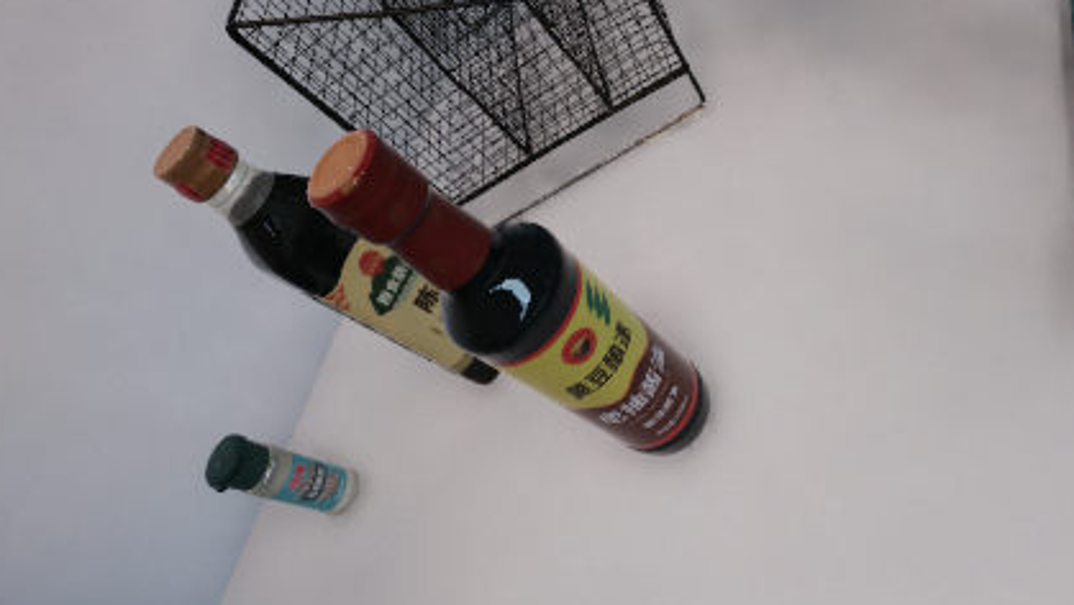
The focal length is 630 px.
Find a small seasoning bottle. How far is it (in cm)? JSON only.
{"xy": [221, 470], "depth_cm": 42.1}
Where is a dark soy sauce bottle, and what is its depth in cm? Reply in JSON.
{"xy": [616, 365], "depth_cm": 29.0}
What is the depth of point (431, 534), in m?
0.44
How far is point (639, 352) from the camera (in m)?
0.30
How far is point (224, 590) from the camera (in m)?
0.52
